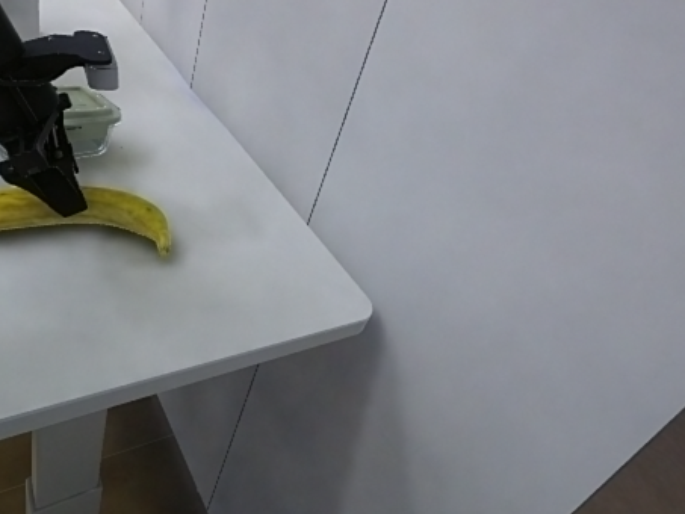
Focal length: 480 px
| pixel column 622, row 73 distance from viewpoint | 325mm. |
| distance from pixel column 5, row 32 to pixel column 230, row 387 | 680mm. |
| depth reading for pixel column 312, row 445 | 706mm. |
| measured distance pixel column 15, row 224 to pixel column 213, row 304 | 194mm. |
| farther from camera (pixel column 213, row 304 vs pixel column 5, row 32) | Pixel column 213, row 304. |
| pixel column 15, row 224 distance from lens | 440mm. |
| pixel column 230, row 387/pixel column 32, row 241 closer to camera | Pixel column 32, row 241. |
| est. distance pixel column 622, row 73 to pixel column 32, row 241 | 515mm. |
